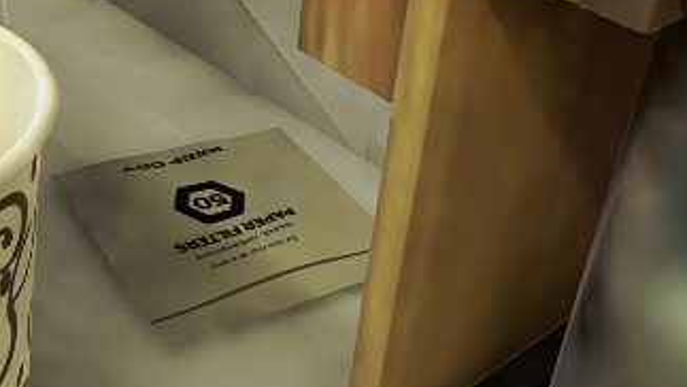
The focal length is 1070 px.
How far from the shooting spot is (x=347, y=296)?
34.7 cm

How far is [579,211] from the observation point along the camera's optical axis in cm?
30.0

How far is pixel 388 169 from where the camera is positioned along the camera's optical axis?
0.23 m

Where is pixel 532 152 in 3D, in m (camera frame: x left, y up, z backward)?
(-0.046, 0.010, -0.262)

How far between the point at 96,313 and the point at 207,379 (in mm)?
44

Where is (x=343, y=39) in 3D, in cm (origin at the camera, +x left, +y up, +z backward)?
(0.0, 3.5, -24.4)

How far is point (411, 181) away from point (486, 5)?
0.04 m

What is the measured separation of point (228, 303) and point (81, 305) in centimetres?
4.5

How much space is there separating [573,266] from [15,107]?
6.64 inches

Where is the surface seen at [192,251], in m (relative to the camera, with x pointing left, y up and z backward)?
(0.049, -0.019, -0.346)

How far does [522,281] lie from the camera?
0.29 metres

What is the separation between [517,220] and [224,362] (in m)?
0.10

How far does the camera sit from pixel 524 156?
0.26 m

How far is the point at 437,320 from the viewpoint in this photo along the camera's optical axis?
26.8cm

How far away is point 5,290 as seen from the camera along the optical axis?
8.14 inches

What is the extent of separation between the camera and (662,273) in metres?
0.21

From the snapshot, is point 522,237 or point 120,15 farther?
point 120,15

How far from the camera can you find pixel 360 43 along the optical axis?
0.24 metres
